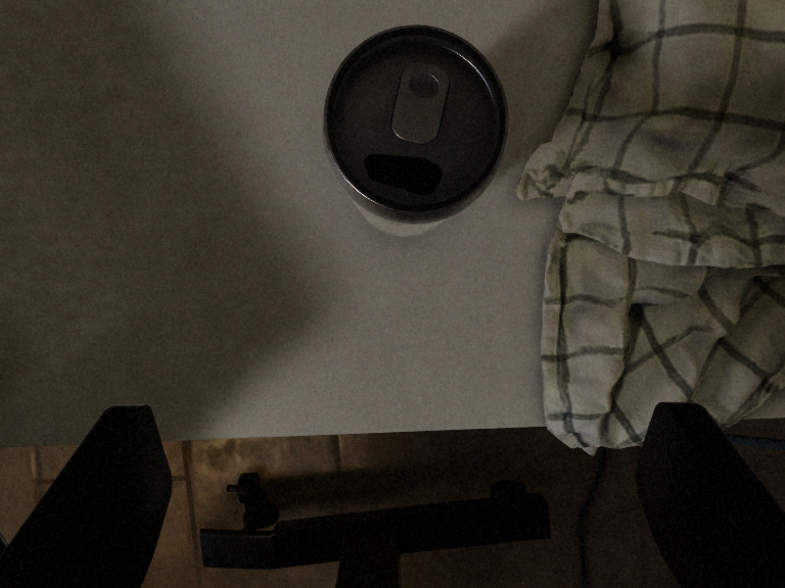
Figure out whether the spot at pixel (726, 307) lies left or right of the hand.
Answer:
right
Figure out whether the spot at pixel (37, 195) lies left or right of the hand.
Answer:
left
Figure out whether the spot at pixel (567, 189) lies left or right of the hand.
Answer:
right
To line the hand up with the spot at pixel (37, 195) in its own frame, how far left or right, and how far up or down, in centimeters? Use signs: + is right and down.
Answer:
[-20.8, 3.3]
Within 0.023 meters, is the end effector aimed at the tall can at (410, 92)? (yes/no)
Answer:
no
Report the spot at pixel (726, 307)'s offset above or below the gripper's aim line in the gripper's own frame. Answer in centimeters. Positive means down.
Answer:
8.3
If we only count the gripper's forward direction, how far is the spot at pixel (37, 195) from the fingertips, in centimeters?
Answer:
21.1
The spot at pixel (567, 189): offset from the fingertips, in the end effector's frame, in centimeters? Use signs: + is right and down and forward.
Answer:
[9.6, 2.7, 20.3]
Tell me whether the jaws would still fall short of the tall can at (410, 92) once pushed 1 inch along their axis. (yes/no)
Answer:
yes
